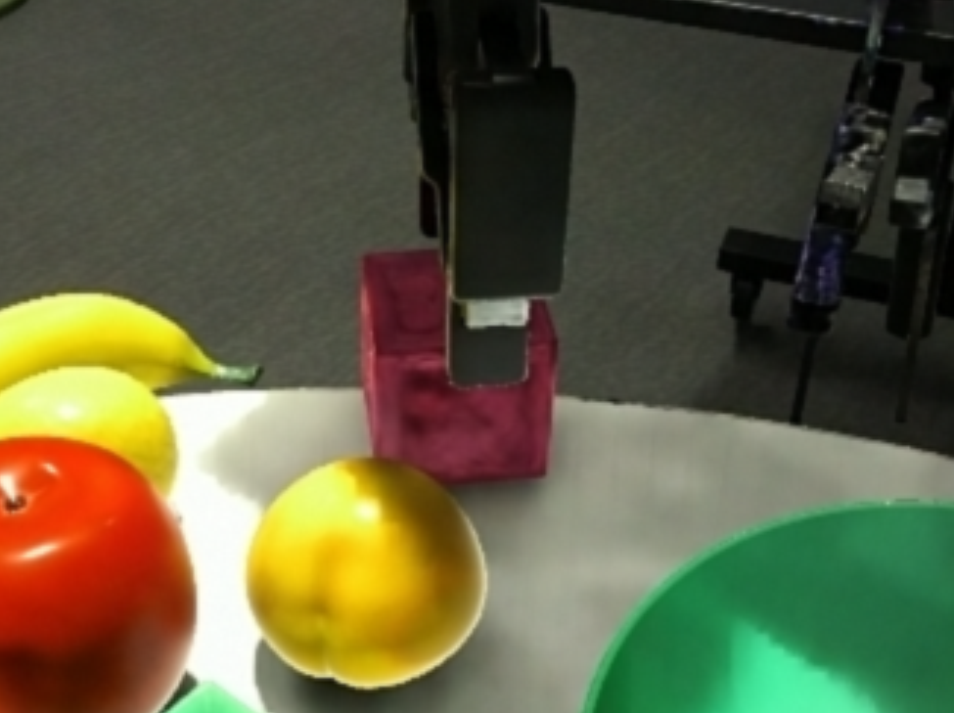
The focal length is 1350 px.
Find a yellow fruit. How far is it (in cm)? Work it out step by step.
Location: (333, 544)
Edges: (282, 658), (447, 493)
Size in pixels = √((447 - 282)² + (658 - 493)²) = 233 px
Actual size ≈ 5.8 cm
Depth = focal length × actual size / size in pixels = 1350 × 5.8 / 233 = 33.6 cm
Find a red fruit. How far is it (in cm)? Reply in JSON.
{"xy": [7, 594], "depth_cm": 28.5}
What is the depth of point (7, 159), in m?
2.162
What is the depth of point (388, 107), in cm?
234.5
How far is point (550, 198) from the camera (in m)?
0.311
